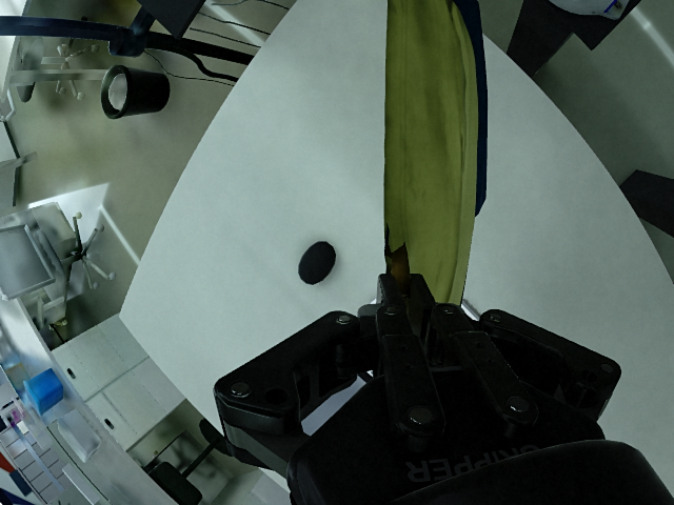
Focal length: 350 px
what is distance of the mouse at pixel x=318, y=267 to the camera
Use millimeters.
599 millimeters
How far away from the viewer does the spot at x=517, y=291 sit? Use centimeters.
50.9 centimeters
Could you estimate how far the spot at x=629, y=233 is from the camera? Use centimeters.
40.7 centimeters
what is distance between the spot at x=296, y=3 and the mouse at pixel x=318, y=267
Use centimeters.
46.8 centimeters
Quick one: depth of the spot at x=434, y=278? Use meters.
0.229 meters
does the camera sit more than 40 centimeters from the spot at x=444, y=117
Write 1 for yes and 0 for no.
0
